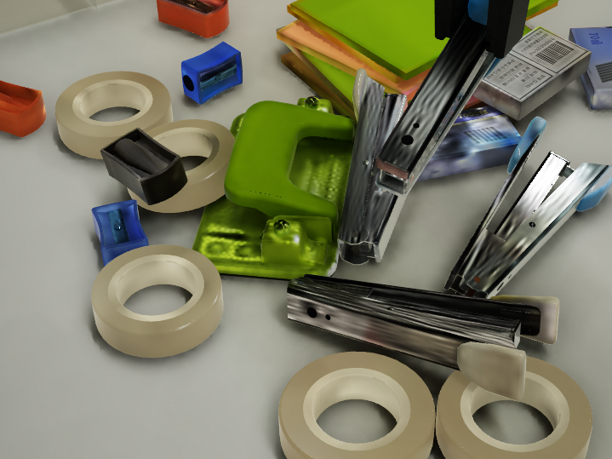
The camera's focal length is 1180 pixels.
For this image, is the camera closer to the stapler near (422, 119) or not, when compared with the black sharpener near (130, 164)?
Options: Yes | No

Yes

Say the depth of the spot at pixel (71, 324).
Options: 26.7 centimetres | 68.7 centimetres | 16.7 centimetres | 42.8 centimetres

42.8 centimetres

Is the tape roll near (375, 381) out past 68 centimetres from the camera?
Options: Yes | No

No

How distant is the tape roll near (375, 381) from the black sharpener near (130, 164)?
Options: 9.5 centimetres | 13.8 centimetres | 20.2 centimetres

13.8 centimetres

